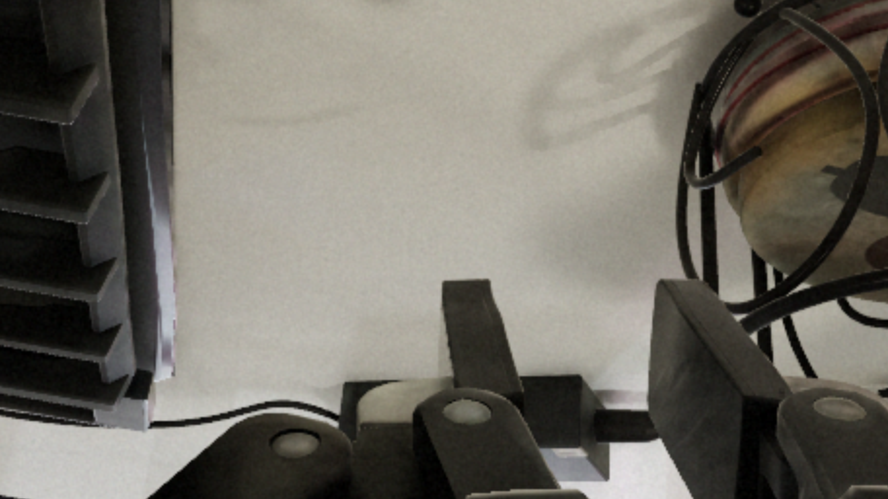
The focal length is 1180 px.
nearest to the jaws — the wire caddy at (772, 303) or the cast iron grate at (78, 182)?
the wire caddy
With 3 inches more along my pointing direction, would I still be short of pixel (150, 180)? Reply YES or NO.
YES
Where is pixel (150, 180) left-right relative to the gripper fingers, and how far?
left by 3.5 inches
